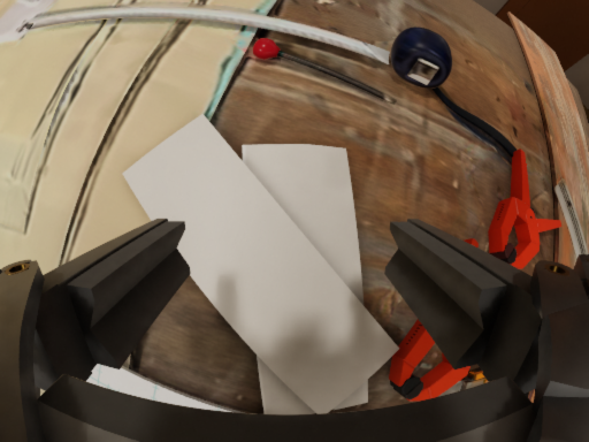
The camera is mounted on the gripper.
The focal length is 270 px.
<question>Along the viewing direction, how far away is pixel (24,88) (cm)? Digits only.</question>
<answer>18.7</answer>
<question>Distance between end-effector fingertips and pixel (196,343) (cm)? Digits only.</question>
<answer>13.0</answer>
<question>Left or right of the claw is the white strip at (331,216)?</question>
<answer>right</answer>
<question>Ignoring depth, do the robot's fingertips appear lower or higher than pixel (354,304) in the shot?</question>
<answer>higher</answer>
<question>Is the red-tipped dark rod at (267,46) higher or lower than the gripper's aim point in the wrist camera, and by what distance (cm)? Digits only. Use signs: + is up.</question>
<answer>13.8</answer>
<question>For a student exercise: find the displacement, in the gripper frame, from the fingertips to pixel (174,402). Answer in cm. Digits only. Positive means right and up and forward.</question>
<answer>(-8.6, -13.5, 1.9)</answer>
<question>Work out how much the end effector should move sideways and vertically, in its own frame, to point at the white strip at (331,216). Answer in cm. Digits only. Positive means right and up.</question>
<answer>(3.3, -1.3)</answer>
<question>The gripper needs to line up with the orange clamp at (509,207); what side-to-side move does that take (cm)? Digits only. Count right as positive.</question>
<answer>22.3</answer>
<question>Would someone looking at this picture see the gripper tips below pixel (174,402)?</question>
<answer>no</answer>
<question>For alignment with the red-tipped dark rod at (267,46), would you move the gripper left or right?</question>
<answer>left</answer>
